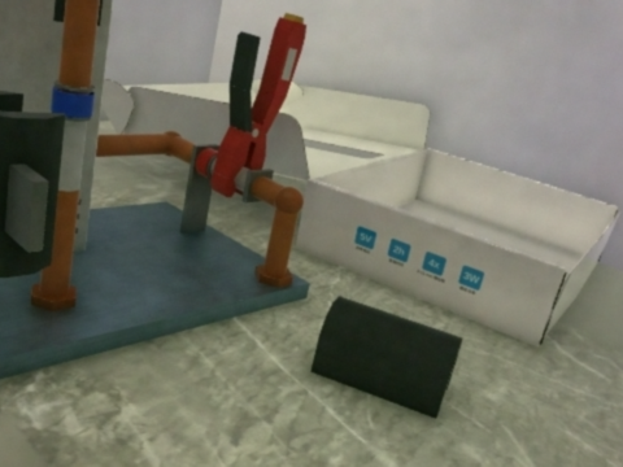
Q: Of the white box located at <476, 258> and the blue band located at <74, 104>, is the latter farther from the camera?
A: no
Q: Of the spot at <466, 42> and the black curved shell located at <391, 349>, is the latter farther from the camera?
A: no
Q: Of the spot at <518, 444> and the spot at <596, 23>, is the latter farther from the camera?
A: yes
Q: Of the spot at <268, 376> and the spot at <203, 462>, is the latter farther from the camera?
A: no
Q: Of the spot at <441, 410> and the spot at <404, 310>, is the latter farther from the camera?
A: yes
